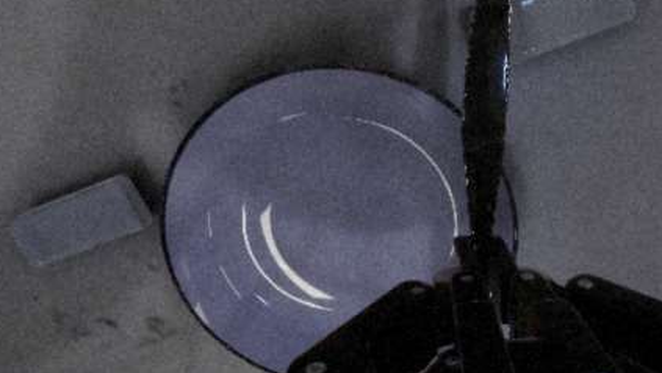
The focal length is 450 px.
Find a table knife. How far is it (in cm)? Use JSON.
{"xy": [481, 149], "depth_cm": 18.1}
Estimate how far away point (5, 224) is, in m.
0.267
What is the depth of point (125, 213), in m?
0.244
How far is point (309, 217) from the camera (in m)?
0.250
